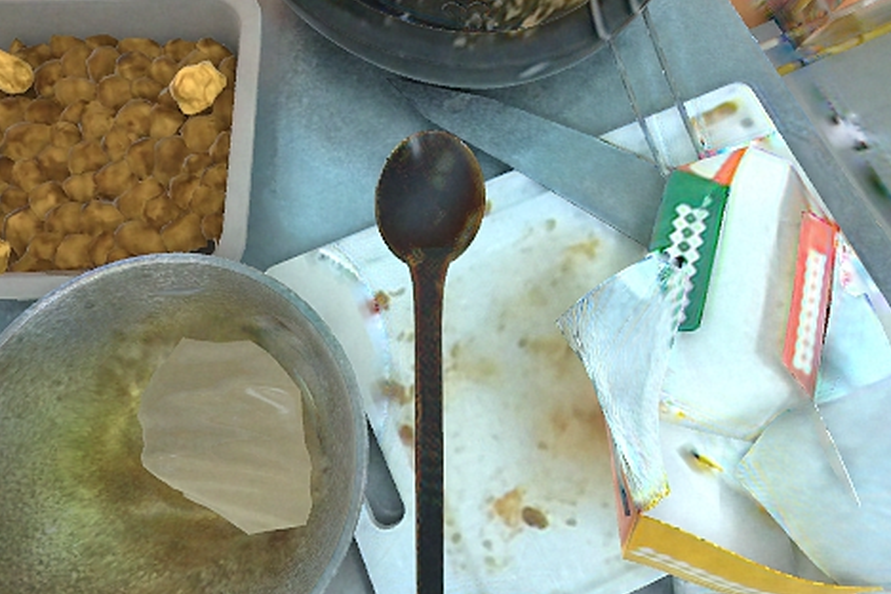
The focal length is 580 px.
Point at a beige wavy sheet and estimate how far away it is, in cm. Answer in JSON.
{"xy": [261, 476], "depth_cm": 28.1}
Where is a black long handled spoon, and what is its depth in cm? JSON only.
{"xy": [450, 202], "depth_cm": 21.0}
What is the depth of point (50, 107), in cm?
37.8
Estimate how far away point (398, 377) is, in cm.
33.8
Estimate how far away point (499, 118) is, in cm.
38.3
